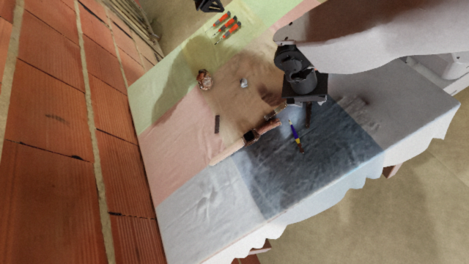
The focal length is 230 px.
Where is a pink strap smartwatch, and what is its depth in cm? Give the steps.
Location: (251, 138)
Edge pixels: (210, 159), (279, 120)
Span in pixels = √((279 − 210)² + (159 − 120)²) = 79 px
Actual span ≈ 24.0 cm
Distance from the camera = focal length × actual span / span in pixels = 230 × 24.0 / 79 = 69.9 cm
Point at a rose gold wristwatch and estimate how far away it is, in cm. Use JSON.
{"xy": [205, 78], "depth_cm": 82.8}
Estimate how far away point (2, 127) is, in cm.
50.6
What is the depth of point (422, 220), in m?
1.02
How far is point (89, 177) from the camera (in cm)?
62.4
